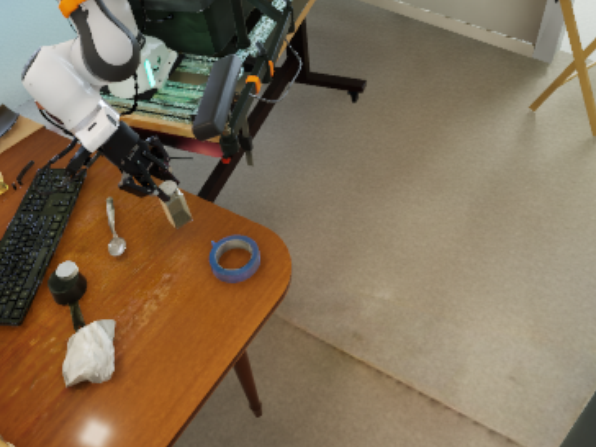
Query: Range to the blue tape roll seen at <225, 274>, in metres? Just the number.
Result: 1.16
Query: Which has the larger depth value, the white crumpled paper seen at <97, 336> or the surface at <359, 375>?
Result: surface at <359, 375>
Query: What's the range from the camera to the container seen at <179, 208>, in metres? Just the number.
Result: 1.19
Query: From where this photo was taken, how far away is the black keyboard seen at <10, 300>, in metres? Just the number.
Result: 1.17
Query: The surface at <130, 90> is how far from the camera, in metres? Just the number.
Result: 1.49
